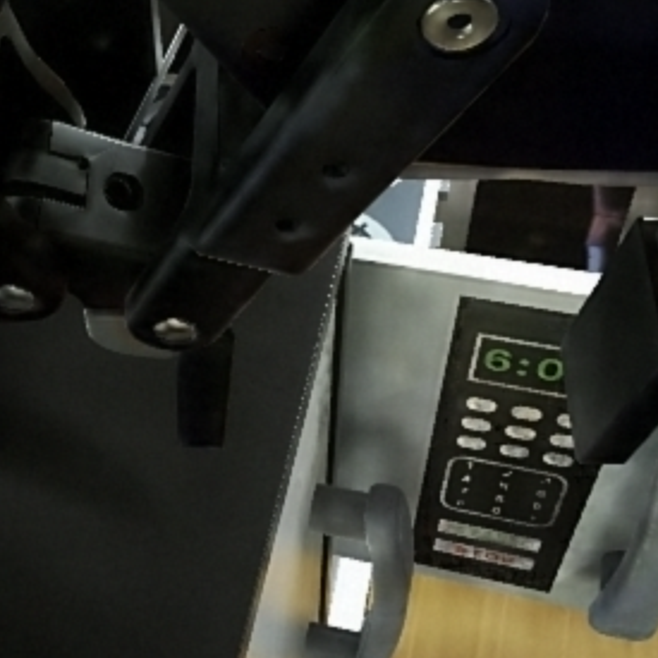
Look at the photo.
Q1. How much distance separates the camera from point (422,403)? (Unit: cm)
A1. Close to 31.5 centimetres.

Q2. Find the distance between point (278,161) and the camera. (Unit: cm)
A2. I'd estimate 8.9 centimetres.

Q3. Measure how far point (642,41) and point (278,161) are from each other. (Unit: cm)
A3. approx 3.0 centimetres

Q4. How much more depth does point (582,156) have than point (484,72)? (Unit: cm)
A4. By about 2.0 centimetres.

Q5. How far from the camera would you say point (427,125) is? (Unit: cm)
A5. 8.5 centimetres, roughly.

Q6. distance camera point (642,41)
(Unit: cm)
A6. Depth: 8.8 centimetres.

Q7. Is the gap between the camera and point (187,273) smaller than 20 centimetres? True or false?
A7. true

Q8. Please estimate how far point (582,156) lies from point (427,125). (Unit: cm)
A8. I'd say 2.2 centimetres.

